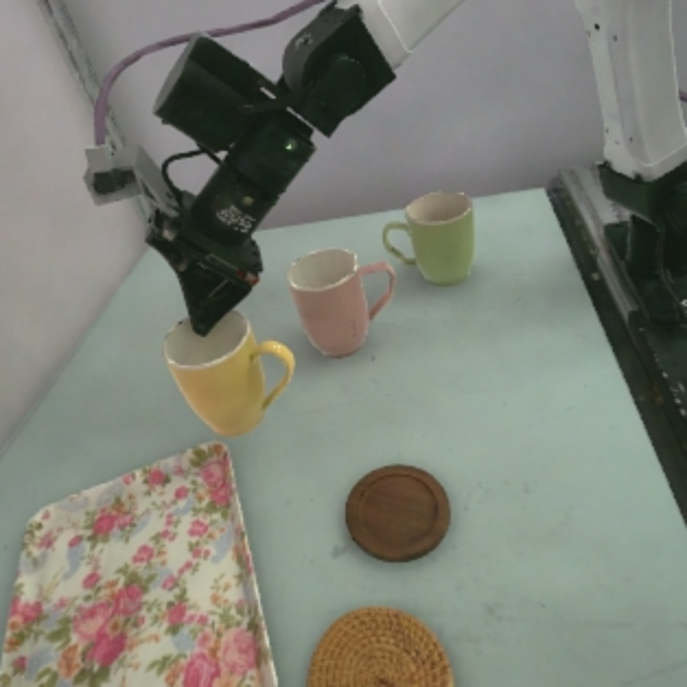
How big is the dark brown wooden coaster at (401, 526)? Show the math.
Real size ≈ 9.0 cm
Opposite edges: (346, 513), (450, 513)
Size in the image = 450 - 346 = 104 px
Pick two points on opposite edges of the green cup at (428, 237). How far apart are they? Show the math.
Real size ≈ 11.5 cm
Opposite edges: (428, 194), (428, 281)
Size in the image = 281 - 194 = 87 px
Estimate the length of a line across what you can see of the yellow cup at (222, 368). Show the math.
Real size ≈ 11.7 cm
Opposite edges: (170, 329), (270, 404)
Size in the image = sqrt((270 - 170)^2 + (404 - 329)^2) = 125 px
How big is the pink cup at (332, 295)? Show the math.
Real size ≈ 11.8 cm
Opposite edges: (288, 269), (373, 319)
Size in the image = sqrt((373 - 288)^2 + (319 - 269)^2) = 99 px
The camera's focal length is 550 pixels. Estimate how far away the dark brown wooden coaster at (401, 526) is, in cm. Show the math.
Distance = focal length * real size / size in the image = 550 * 9.0 / 104 = 47.6 cm
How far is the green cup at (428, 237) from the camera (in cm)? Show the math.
Distance = focal length * real size / size in the image = 550 * 11.5 / 87 = 72.7 cm
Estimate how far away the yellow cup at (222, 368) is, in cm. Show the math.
Distance = focal length * real size / size in the image = 550 * 11.7 / 125 = 51.5 cm
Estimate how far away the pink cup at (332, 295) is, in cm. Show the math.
Distance = focal length * real size / size in the image = 550 * 11.8 / 99 = 65.6 cm
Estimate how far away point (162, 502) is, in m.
0.556
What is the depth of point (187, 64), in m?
0.385
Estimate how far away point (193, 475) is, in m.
0.574
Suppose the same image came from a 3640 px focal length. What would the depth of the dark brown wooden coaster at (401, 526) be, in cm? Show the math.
Distance = focal length * real size / size in the image = 3640 * 9.0 / 104 = 315.0 cm
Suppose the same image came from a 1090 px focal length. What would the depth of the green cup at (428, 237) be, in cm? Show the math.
Distance = focal length * real size / size in the image = 1090 * 11.5 / 87 = 144.1 cm
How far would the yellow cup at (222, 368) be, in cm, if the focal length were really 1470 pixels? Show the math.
Distance = focal length * real size / size in the image = 1470 * 11.7 / 125 = 137.6 cm
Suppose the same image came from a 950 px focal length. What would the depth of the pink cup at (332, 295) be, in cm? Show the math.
Distance = focal length * real size / size in the image = 950 * 11.8 / 99 = 113.2 cm
